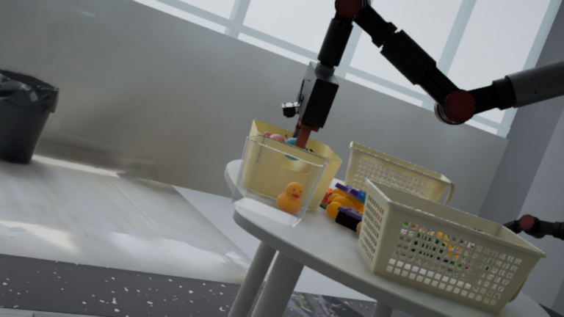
how wide the cream mesh basket at (x=496, y=301) is (cm)? Return JSON. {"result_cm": 24.2}
In the actual world, the clear plastic box at (x=280, y=171) is how far from the cream mesh basket at (x=496, y=301) (cm)? Return JSON. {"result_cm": 36.5}
How wide is the clear plastic box at (x=280, y=171) from the gripper's point of view (cm)? Return JSON. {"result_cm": 12.1}
